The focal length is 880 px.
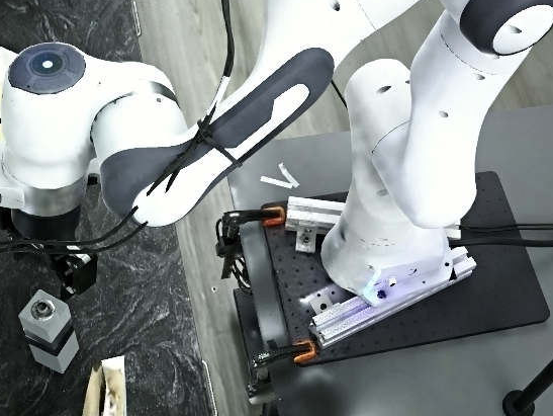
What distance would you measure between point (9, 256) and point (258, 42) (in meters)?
1.569

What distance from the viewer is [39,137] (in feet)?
2.811

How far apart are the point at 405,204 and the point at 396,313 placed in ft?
1.279

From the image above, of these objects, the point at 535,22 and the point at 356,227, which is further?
the point at 356,227

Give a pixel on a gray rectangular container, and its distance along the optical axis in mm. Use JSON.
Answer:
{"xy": [54, 329], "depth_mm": 1152}

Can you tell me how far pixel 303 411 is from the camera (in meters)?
1.394

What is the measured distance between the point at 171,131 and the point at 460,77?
1.185ft

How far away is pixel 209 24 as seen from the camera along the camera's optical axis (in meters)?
2.784

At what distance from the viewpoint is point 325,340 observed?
1.397 m

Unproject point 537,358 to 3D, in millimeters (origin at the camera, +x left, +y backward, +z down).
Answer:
(-442, -1472, 255)

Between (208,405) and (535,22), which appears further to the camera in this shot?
(208,405)

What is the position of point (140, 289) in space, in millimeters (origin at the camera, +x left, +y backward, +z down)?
(206, -1343, 124)

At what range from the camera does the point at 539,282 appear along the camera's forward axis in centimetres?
154.6

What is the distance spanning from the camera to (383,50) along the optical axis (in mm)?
2796

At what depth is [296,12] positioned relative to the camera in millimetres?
828

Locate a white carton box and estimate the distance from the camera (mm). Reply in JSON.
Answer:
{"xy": [112, 375], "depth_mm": 1099}

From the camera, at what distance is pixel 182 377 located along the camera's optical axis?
1277 mm

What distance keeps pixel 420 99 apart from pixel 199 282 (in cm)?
133.8

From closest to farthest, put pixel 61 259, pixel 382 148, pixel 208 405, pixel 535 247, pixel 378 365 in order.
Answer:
1. pixel 61 259
2. pixel 382 148
3. pixel 208 405
4. pixel 378 365
5. pixel 535 247
